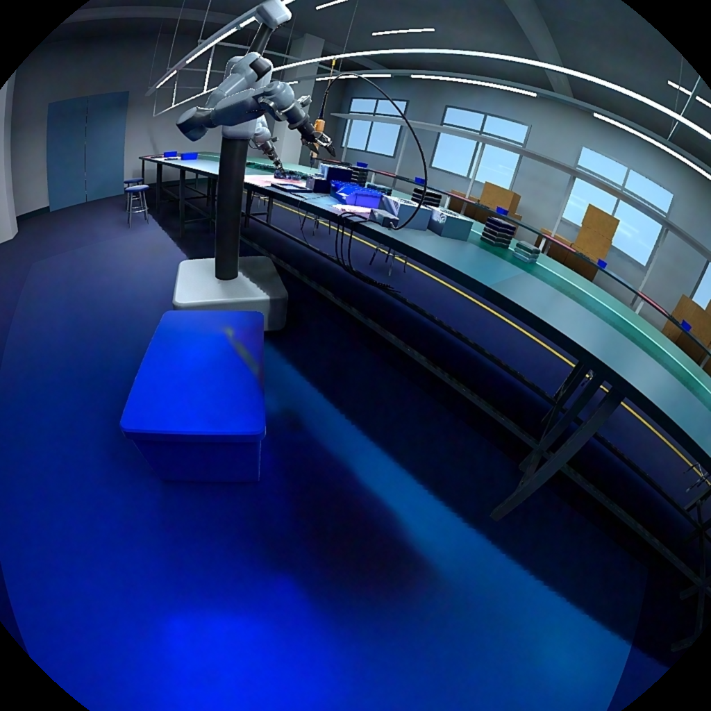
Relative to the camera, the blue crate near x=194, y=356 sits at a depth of 90 centimetres.
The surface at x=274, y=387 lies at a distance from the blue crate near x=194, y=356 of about 47 centimetres.
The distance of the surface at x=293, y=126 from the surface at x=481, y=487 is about 149 centimetres.
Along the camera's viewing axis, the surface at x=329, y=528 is 88 centimetres out.
